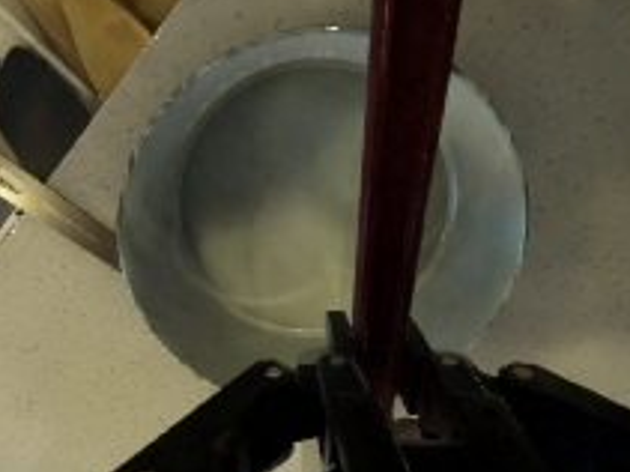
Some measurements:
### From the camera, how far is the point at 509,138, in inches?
About 7.2 inches

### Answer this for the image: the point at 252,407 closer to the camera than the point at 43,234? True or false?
True

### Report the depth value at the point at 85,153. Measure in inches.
About 9.4 inches

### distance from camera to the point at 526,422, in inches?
About 4.6 inches

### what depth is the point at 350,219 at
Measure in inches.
About 10.0 inches

